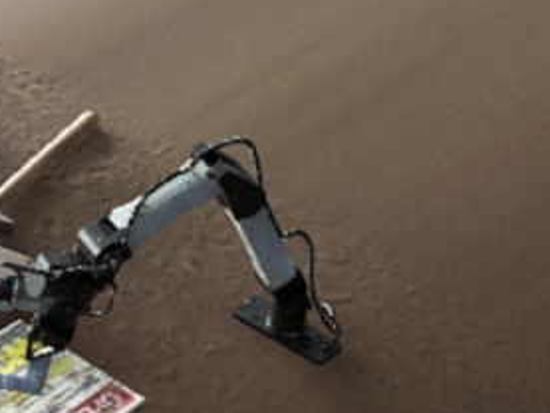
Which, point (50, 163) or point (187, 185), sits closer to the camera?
point (187, 185)

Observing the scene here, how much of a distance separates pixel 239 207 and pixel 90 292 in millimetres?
282

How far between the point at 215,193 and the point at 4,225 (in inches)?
23.99

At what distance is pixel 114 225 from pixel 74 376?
0.341 m

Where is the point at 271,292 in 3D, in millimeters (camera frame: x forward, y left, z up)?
(4615, 7, -147)

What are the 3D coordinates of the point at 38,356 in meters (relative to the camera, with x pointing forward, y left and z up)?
(4.474, 0.392, -0.249)

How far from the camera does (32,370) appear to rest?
14.990 ft

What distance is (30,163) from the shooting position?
5036 mm

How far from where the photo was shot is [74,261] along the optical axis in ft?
14.316

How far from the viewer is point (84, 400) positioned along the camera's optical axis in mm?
4527

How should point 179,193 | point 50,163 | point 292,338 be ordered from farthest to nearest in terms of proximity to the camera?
point 50,163 > point 292,338 > point 179,193

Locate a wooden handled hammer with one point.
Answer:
[28, 173]

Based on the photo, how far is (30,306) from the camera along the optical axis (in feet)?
14.522

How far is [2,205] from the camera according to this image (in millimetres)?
4939

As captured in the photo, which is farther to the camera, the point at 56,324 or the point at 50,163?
the point at 50,163

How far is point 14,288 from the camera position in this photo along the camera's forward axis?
4419 millimetres

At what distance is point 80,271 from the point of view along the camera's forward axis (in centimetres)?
432.8

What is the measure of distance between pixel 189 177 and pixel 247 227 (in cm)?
16.1
